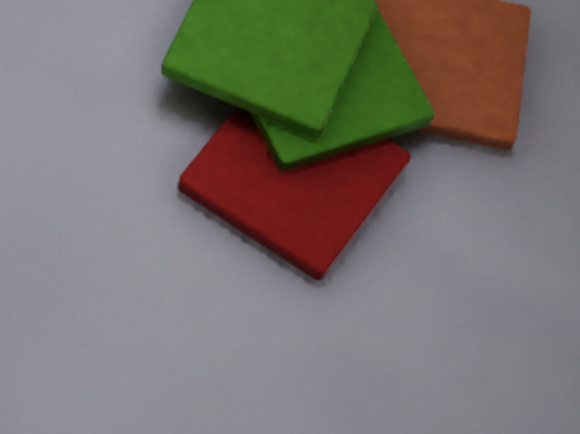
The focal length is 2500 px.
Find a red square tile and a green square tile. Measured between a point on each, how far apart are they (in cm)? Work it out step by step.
Red square tile: at (315, 209), depth ≈ 36.7 cm
Green square tile: at (294, 63), depth ≈ 37.3 cm
Offset in the image plane ≈ 2.2 cm
Depth offset = 37.3 − 36.7 = 0.6 cm
Straight-line distance = √(offset in the image plane² + depth offset²) = √(2.2² + 0.6²) = 2.3 cm
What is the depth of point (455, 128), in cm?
37.8
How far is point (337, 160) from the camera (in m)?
0.372
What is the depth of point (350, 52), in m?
0.375
